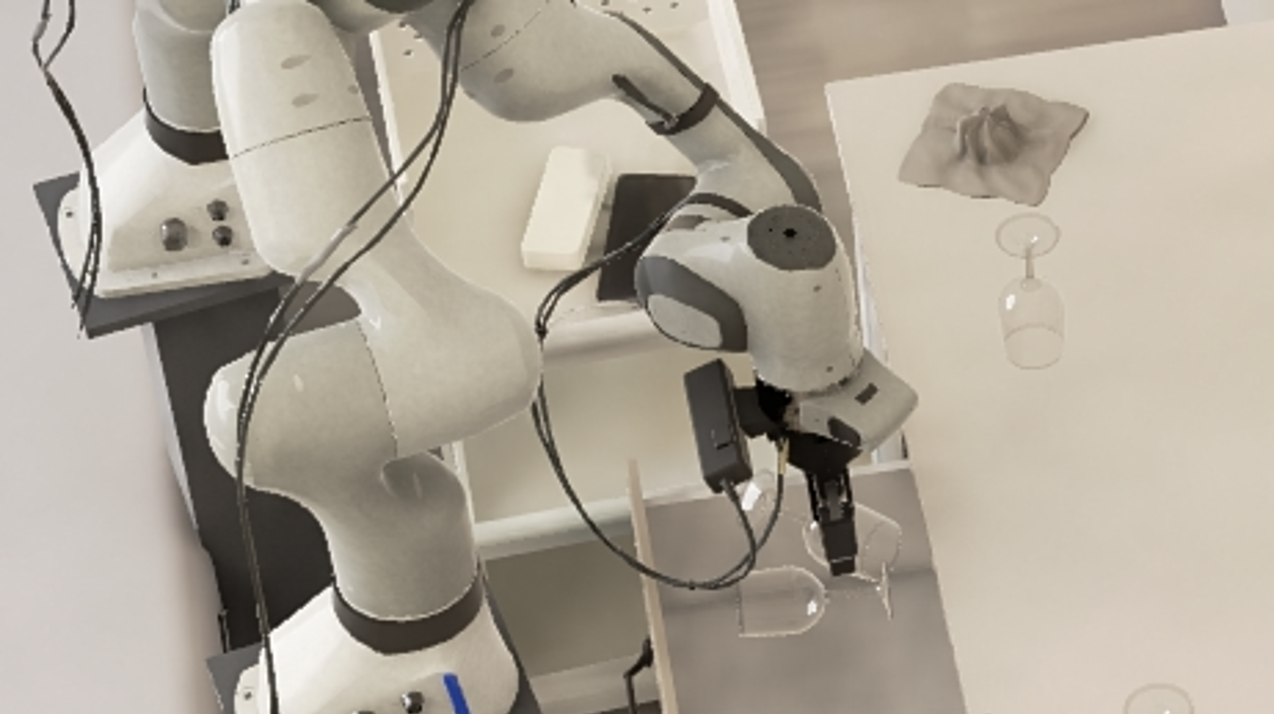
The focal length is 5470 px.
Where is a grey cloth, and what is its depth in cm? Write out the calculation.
Position in the image: (1002, 133)
Endpoints: (921, 128), (1063, 158)
Size in pixels = √((1063 − 921)² + (158 − 128)²) = 145 px
True size ≈ 13.1 cm
Depth = focal length × true size / size in pixels = 5470 × 13.1 / 145 = 494.2 cm
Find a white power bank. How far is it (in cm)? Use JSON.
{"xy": [574, 177], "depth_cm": 508.7}
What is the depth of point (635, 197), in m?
5.084
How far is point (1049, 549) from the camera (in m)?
4.429
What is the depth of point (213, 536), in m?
4.939
